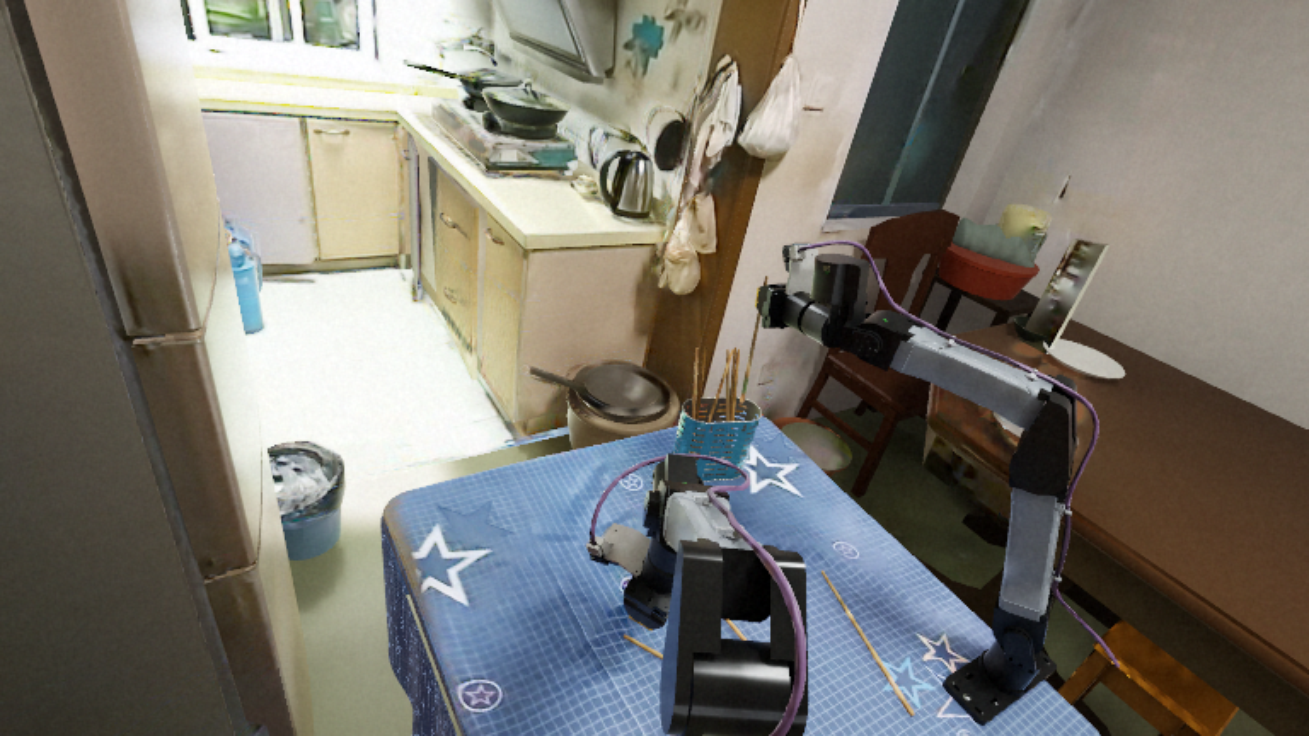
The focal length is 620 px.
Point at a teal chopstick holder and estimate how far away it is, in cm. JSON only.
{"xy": [711, 438], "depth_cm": 113.0}
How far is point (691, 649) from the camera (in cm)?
41.1
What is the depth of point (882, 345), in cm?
82.5
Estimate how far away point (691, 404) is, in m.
1.168
